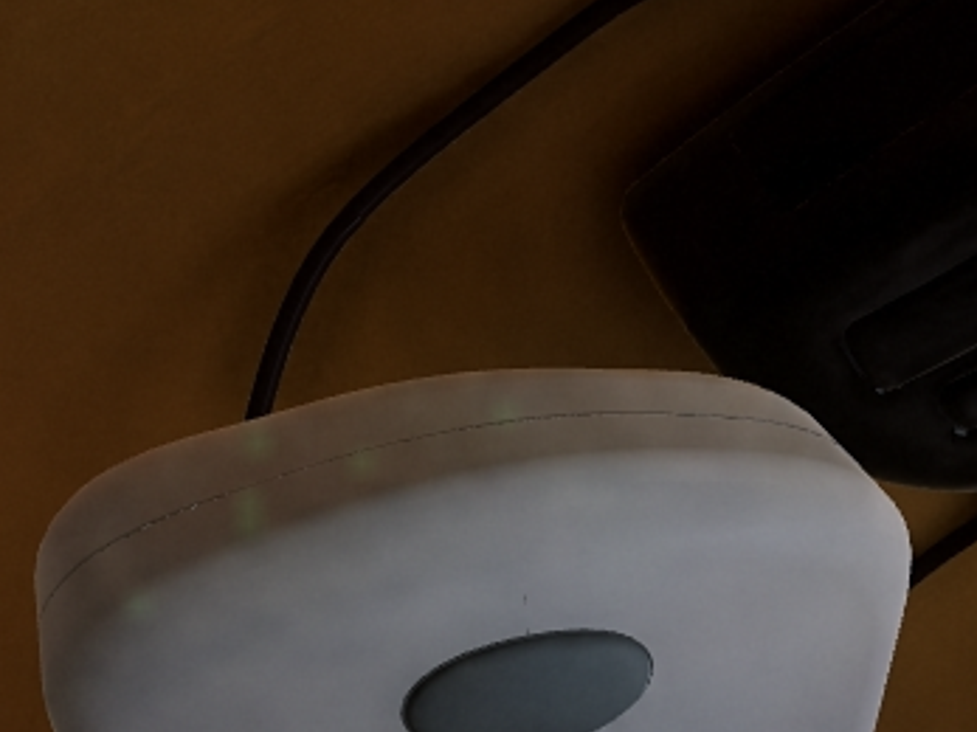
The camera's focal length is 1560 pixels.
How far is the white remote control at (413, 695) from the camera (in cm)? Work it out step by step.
Real size ≈ 5.7 cm
Opposite edges: (45, 695), (880, 695)
Size in pixels = 880 − 45 = 835 px
Distance = focal length × real size / size in pixels = 1560 × 5.7 / 835 = 10.6 cm
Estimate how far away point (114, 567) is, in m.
0.101
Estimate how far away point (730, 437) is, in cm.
10.6
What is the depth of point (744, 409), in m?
0.113
